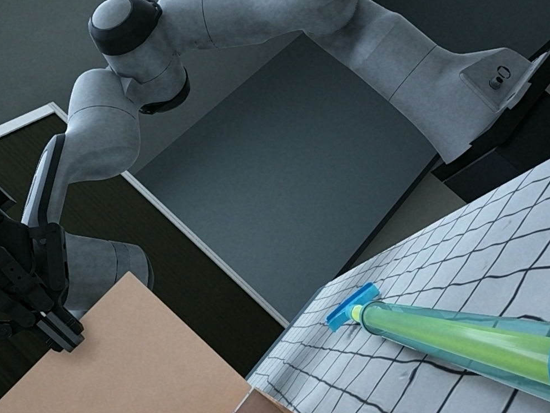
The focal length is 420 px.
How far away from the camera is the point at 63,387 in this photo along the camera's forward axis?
371mm

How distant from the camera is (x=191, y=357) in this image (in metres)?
0.403

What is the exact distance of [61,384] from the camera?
0.371m

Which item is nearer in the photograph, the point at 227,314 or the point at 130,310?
the point at 130,310

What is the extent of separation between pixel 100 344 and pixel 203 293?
100.4cm

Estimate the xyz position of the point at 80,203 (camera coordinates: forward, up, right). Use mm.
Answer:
(1374, 8, -635)

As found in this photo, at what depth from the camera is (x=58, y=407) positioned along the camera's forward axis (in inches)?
14.42

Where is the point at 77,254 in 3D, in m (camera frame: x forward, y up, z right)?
(0.512, -0.058, -0.240)

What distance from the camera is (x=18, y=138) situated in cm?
141.2

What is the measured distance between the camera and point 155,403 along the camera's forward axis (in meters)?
0.386

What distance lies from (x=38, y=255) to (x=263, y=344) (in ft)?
3.280

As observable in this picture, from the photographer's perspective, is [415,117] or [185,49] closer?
[415,117]

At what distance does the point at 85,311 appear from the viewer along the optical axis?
564mm

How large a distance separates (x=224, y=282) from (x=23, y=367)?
1.995 ft

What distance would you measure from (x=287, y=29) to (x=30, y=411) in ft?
1.976

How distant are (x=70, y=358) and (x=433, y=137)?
57.6cm

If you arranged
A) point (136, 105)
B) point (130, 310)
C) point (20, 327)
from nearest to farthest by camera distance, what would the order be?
point (20, 327) → point (130, 310) → point (136, 105)

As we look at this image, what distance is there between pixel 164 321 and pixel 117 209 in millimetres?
1095

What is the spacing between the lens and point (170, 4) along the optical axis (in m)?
0.713

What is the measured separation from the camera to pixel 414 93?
25.20 inches

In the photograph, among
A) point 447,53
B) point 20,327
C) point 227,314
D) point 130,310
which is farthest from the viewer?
point 227,314

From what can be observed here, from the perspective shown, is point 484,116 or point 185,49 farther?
point 185,49

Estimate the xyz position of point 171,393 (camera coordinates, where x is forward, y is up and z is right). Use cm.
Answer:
(39.1, -17.5, -9.7)
